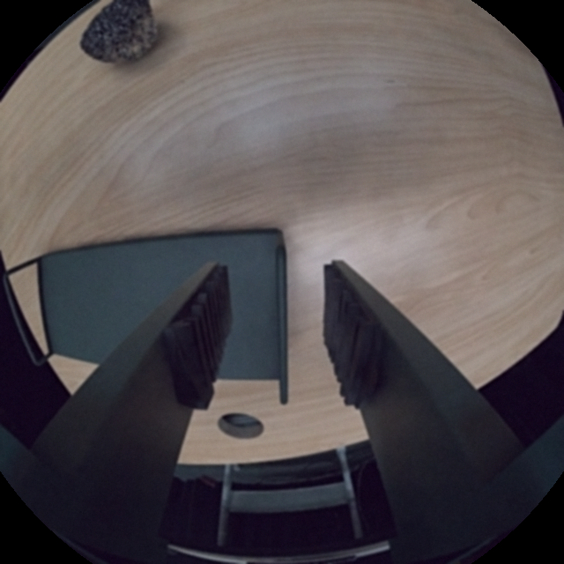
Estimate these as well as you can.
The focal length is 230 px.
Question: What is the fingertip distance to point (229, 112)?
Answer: The distance separating point (229, 112) from the fingertips is 0.125 m.

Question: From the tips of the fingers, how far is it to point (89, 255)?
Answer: Right now, point (89, 255) is 0.157 m from the gripper tips.

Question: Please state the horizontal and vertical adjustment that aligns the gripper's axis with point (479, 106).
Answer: Aligning the claw with point (479, 106) in the end effector's frame takes 0.179 m to the right and 0.141 m up.

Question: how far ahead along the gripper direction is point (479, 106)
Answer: The remaining forward travel before the fingers are even with point (479, 106) is 0.079 m.

